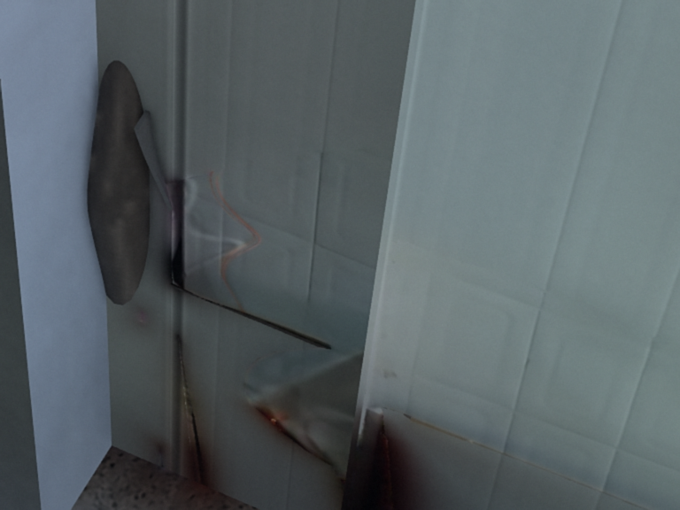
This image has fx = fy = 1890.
need distance the point at (367, 50) to the point at (239, 275)
I need it in cm. Just the number.

81

Give the depth of the point at (367, 50) relative to the camera. I need it in cm. Just the number.

334

Can you tell how far the point at (93, 3) is from the camera, in cm? Just the number.

355

Find the distance between the point at (239, 275) and the camera. I need it in cm. Just the number.

400

If you stretched a string from the point at (129, 166) straight to the point at (93, 3), how long would it be, in cm? Just the number.

39

For this image, determine the depth of the point at (119, 204). I need it in cm. Just the number.

388

